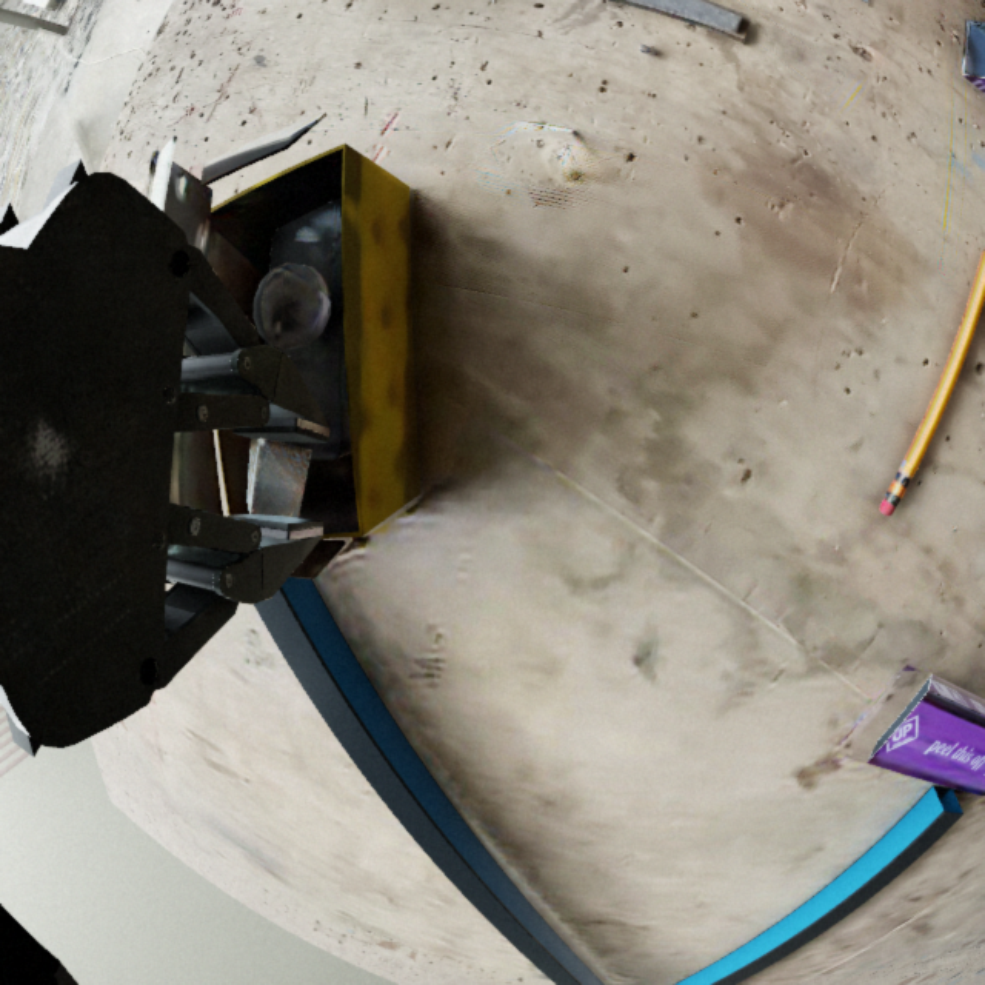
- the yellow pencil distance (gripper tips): 27.5 cm.
